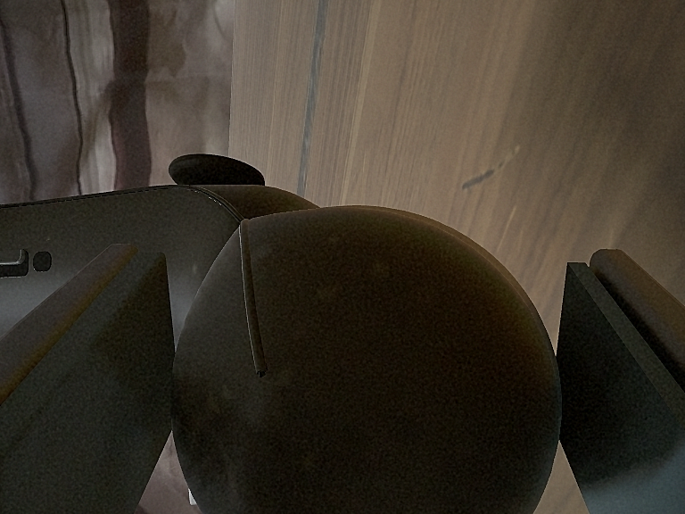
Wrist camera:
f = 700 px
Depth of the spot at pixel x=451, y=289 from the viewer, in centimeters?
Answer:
About 5.0 centimeters
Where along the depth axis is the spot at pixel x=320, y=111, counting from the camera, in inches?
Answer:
About 15.7 inches
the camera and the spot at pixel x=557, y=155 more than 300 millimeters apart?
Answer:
No
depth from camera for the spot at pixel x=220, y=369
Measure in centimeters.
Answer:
About 4.8 centimeters
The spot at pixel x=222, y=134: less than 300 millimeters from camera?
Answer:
No
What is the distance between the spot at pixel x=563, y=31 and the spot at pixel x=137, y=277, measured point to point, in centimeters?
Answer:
About 14.4 centimeters
